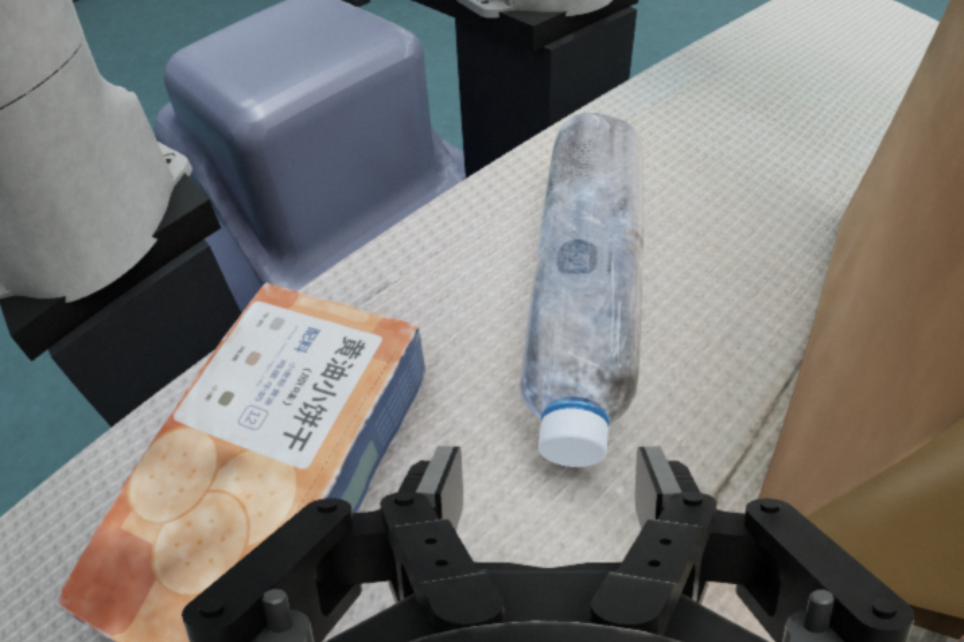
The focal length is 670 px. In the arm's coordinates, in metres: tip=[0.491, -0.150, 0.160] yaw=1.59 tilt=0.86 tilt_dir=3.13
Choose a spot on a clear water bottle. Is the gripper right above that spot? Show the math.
Clear water bottle: pixel (594, 311)
Going straight down, the gripper lands at: (542, 585)
Gap right in the image ≈ 0.024 m
Gap up in the image ≈ 0.117 m
Image right, in the arm's axes = (cos(yaw), sin(yaw)) = (cos(1.59), sin(1.59)) = (-0.019, 1.000)
Image up, in the arm's axes = (-sin(yaw), cos(yaw)) = (-1.000, -0.019)
Move = gap right × image right + gap up × image up = 0.024 × (-0.019, 1.000) + 0.117 × (-1.000, -0.019) = (-0.117, 0.022) m
New position = tip + move = (0.491, -0.150) + (-0.117, 0.022) = (0.374, -0.128) m
Distance to move = √((-0.117)² + 0.022²) = 0.119 m
Lined up (within 0.02 m)? 0.119 ≥ 0.02, so no
